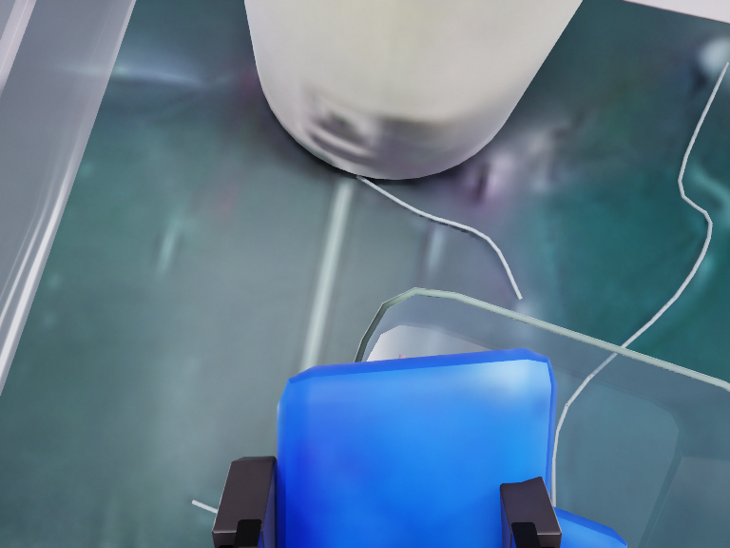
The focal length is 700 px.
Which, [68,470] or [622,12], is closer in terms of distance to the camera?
[68,470]

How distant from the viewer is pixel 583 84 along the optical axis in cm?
26.4

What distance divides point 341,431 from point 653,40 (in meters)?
0.22

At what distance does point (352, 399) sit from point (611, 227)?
161 mm

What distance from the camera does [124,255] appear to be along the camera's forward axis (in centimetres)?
24.0

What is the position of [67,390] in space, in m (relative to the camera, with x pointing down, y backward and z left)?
(0.039, -0.230, 0.099)

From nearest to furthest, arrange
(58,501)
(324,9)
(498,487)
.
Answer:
(498,487), (324,9), (58,501)

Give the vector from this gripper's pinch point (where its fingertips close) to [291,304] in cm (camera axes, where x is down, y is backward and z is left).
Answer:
(-3.1, -10.6, 2.9)

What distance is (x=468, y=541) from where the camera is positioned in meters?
0.12

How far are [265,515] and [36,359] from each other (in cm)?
14.7

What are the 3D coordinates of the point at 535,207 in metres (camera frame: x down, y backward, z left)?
(-0.024, -0.253, -0.062)

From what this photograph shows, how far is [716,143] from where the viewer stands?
262 mm

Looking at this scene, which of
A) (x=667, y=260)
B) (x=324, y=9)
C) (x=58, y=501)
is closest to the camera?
(x=324, y=9)

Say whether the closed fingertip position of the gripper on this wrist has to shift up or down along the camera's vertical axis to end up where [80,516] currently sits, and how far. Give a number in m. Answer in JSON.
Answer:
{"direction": "down", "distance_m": 0.036}

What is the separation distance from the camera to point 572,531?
193 mm

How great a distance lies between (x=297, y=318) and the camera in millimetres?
240

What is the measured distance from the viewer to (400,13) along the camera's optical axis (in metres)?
0.14

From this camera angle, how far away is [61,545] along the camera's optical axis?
221mm

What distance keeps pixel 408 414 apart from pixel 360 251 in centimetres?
12.4

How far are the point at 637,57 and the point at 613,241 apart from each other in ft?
0.24

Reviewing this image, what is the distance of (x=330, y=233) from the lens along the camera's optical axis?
24.6 cm

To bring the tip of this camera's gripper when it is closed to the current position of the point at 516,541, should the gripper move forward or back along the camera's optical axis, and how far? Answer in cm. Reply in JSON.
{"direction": "back", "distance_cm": 2.2}

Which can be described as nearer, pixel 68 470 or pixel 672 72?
pixel 68 470

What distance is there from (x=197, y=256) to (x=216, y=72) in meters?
0.07

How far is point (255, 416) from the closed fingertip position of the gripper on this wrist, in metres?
0.11

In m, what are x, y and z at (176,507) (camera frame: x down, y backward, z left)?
(0.076, -0.225, 0.061)
